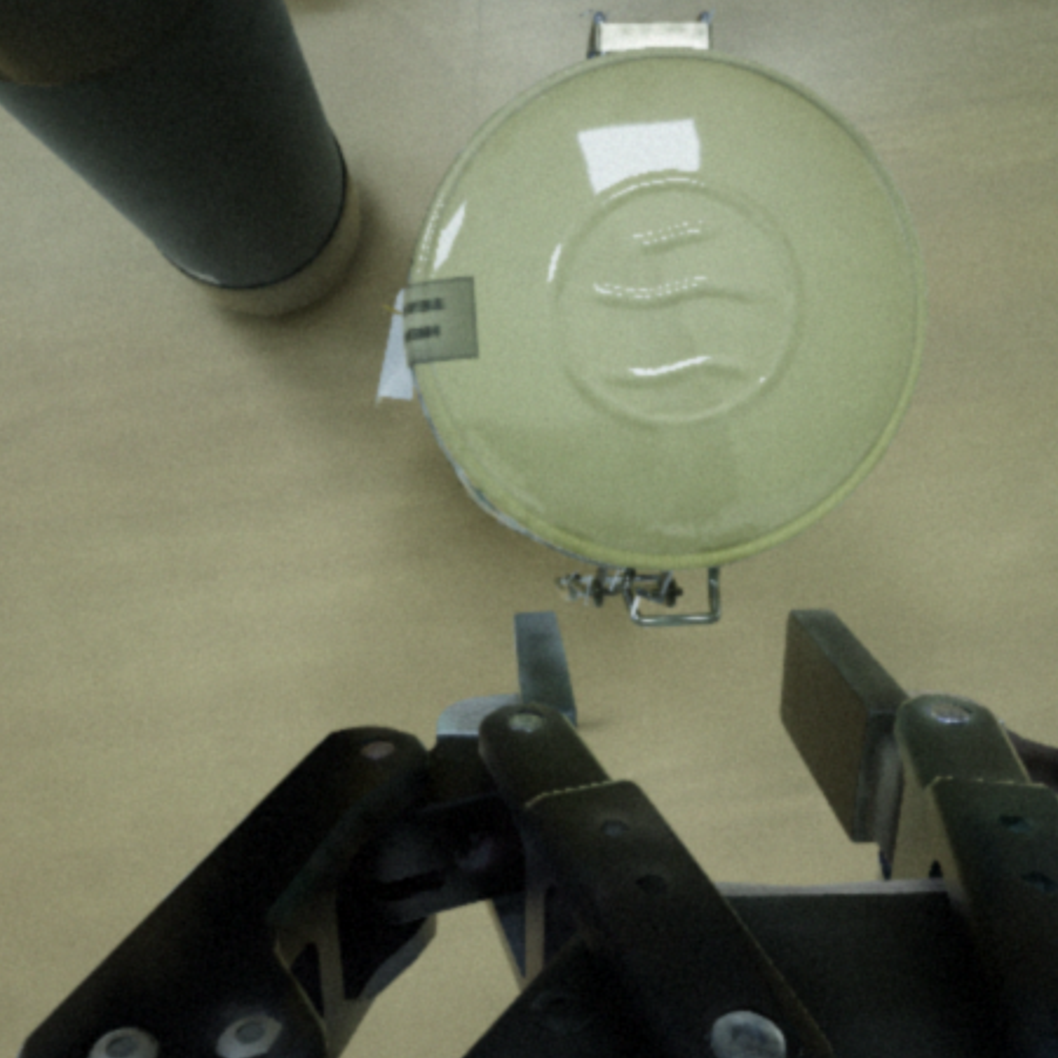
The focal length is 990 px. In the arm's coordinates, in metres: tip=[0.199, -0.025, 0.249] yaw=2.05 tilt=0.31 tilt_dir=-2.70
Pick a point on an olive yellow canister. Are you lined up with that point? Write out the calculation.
Olive yellow canister: at (688, 207)
Going straight down, the gripper lands at: (571, 596)
Error right in the picture: about 0.006 m
Error up in the picture: about 0.078 m
Picture right, in the arm's axes = (cos(yaw), sin(yaw)) = (cos(2.05), sin(2.05)) = (-0.461, 0.887)
Picture up, in the arm's axes = (-sin(yaw), cos(yaw)) = (-0.887, -0.461)
Move = error right * picture right + error up * picture up = 0.006 * (-0.461, 0.887) + 0.078 * (-0.887, -0.461) = (-0.072, -0.031) m
Goal = tip + move = (0.199, -0.025) + (-0.072, -0.031) = (0.127, -0.056) m
Distance to move = sqrt((-0.072)^2 + (-0.031)^2) = 0.078 m
Lined up (within 0.02 m)? 0.078 >= 0.02, so no
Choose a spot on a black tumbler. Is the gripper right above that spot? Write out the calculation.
Black tumbler: at (245, 233)
Going straight down, the gripper lands at: (571, 596)
Error right in the picture: about -0.091 m
Error up in the picture: about 0.103 m
Picture right, in the arm's axes = (cos(yaw), sin(yaw)) = (cos(2.05), sin(2.05)) = (-0.461, 0.887)
Picture up, in the arm's axes = (-sin(yaw), cos(yaw)) = (-0.887, -0.461)
Move = error right * picture right + error up * picture up = -0.091 * (-0.461, 0.887) + 0.103 * (-0.887, -0.461) = (-0.049, -0.128) m
Goal = tip + move = (0.199, -0.025) + (-0.049, -0.128) = (0.150, -0.153) m
Distance to move = sqrt((-0.049)^2 + (-0.128)^2) = 0.137 m
Lined up (within 0.02 m)? 0.137 >= 0.02, so no
